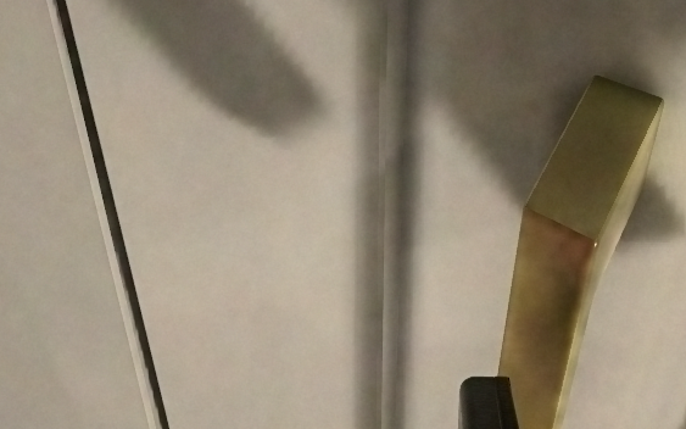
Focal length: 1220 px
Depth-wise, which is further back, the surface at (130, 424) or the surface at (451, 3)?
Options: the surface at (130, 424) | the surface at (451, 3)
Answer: the surface at (130, 424)
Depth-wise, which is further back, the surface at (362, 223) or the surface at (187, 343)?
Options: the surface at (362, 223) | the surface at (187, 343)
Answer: the surface at (187, 343)
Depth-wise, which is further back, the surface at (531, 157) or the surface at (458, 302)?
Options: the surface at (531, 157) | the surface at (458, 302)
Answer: the surface at (458, 302)
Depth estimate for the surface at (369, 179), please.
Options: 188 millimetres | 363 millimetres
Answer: 188 millimetres
